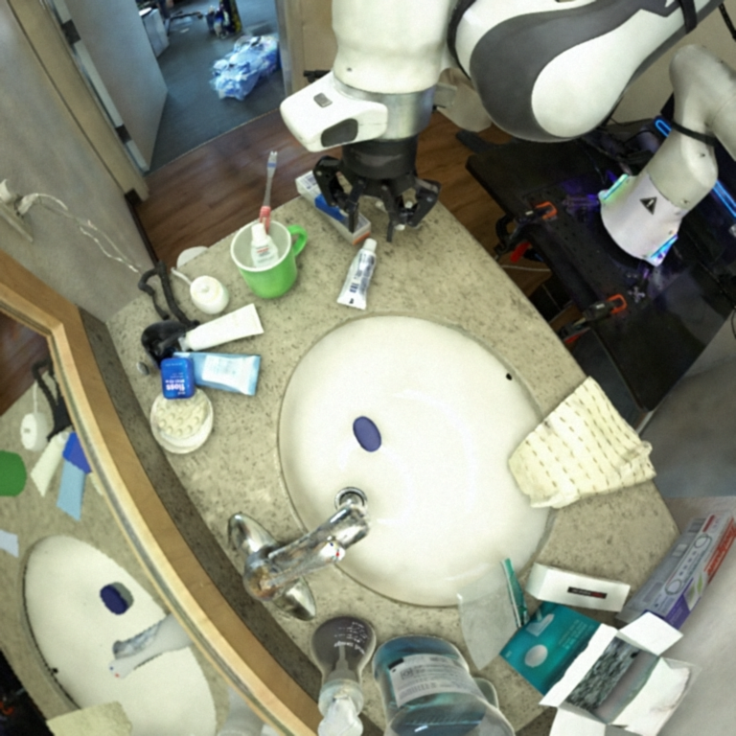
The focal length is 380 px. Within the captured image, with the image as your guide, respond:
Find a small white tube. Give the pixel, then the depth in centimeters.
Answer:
(357, 293), 50.3 centimeters

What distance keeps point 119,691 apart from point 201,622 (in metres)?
0.14

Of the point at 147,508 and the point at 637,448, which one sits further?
the point at 637,448

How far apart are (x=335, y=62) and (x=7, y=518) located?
1.318 feet

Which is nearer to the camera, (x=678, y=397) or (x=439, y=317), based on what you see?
(x=439, y=317)

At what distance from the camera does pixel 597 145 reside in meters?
0.71

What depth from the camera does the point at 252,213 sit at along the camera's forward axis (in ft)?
5.04

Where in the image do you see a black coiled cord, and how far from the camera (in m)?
[169,296], 0.481 m

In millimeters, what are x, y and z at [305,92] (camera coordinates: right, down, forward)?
(-53, -231, 255)

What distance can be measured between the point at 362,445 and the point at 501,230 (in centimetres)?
61.6

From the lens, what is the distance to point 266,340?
48.7cm

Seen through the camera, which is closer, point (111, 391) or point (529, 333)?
point (111, 391)

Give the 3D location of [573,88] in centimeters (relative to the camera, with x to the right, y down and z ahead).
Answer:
(11.6, -15.8, 14.9)

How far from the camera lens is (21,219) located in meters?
0.33

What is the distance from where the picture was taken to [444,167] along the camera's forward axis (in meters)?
1.67

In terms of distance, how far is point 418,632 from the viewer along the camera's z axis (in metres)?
0.39

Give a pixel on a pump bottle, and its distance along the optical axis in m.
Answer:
(340, 639), 0.344 m

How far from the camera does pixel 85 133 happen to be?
103.5cm

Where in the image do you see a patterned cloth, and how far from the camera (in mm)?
(560,470), 450 mm

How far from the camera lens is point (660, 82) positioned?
1.03 meters

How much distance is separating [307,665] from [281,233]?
0.55m

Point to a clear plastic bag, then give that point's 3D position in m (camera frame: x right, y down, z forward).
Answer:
(484,605), at (0.147, 0.299, 0.395)
